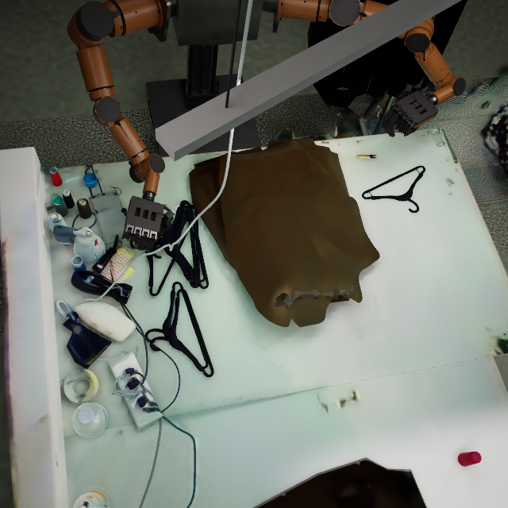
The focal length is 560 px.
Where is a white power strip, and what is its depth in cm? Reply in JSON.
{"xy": [147, 398], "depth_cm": 195.2}
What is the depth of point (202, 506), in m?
1.86
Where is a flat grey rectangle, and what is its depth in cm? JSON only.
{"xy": [110, 217], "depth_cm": 225.3}
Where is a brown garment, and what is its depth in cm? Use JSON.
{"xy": [304, 213], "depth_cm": 227.0}
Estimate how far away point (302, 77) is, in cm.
110.2
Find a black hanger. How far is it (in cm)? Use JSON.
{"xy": [171, 335], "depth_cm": 207.9}
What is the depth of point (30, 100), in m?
3.34
